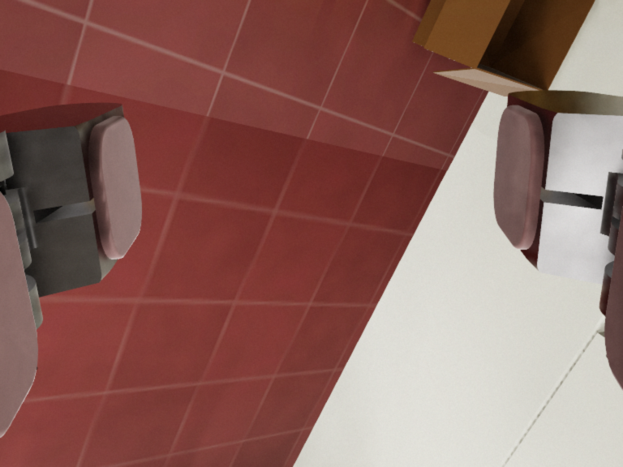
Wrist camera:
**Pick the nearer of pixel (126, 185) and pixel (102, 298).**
pixel (126, 185)

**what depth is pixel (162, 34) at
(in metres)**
1.39 meters

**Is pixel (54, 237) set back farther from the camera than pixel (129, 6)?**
no

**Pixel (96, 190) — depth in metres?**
0.12 meters

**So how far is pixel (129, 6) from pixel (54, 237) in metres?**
1.36 meters

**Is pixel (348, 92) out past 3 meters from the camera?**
no

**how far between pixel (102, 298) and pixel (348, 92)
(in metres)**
1.00 meters

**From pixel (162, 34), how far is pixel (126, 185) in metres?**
1.38 meters

